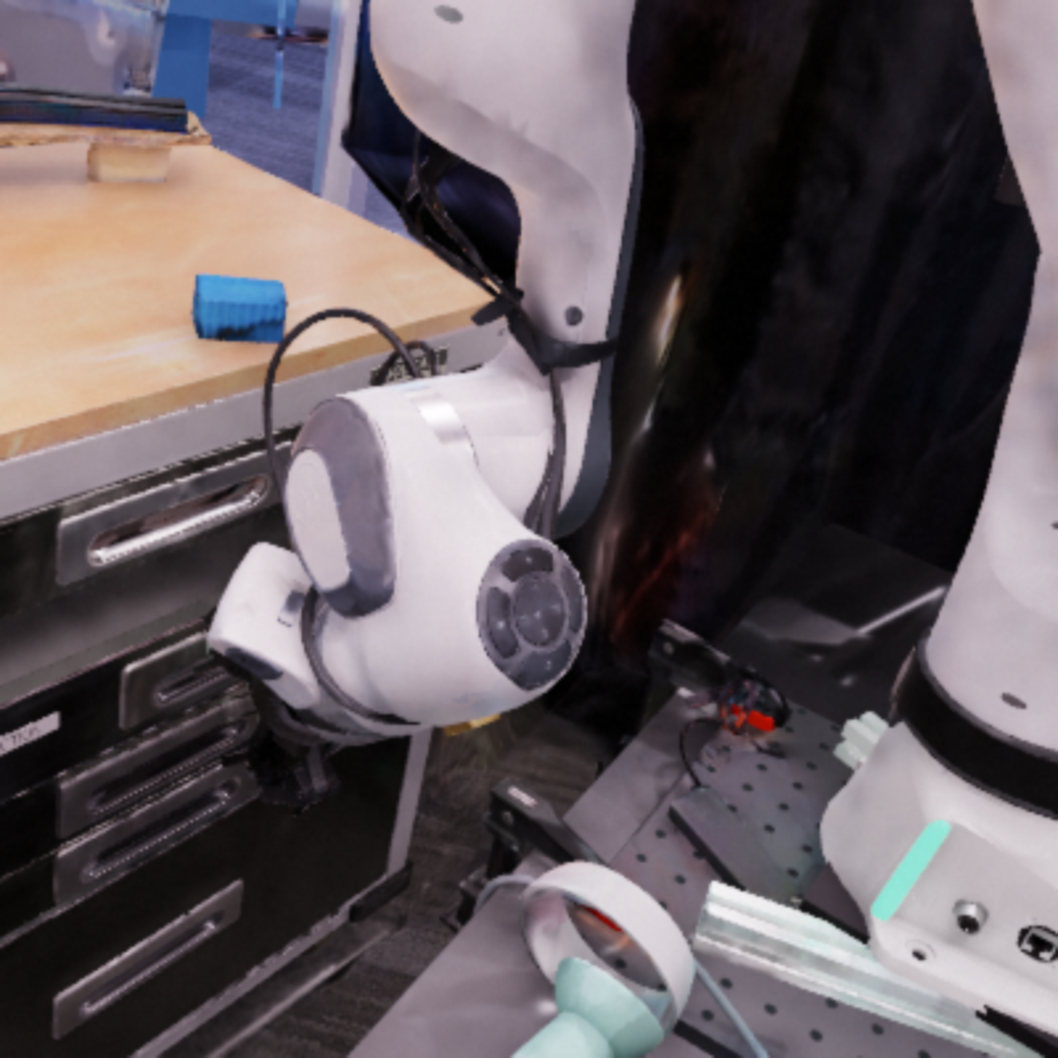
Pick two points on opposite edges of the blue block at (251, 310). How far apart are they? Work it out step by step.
Physical span: about 6.4 cm
Edge pixels: (193, 305), (285, 314)
Span in pixels = sqrt((285 - 193)^2 + (314 - 305)^2) = 92 px
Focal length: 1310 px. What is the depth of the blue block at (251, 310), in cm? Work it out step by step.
Depth = focal length * physical span / span in pixels = 1310 * 6.4 / 92 = 91.1 cm
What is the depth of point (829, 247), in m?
1.649
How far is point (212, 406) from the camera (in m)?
0.898
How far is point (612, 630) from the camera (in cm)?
210.7
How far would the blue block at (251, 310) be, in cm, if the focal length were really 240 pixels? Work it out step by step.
Depth = focal length * physical span / span in pixels = 240 * 6.4 / 92 = 16.7 cm
